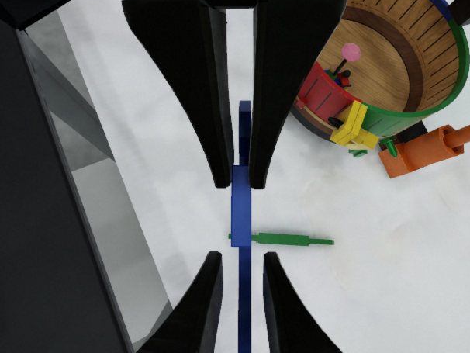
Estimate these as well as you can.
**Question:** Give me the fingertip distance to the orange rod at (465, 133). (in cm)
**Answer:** Around 26.8 centimeters

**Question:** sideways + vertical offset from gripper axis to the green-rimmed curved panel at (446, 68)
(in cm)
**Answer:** Right: 22.9 centimeters, up: 8.0 centimeters

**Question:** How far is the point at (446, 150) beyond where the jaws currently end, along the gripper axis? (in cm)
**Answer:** Around 16.4 centimeters

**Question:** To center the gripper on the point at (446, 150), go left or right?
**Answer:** Right

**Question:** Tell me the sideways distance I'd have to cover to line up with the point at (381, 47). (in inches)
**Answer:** Right: 7.4 inches

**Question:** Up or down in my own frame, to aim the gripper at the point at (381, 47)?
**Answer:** Up

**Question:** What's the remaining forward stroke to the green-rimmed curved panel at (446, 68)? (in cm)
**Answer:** Around 22.0 centimeters

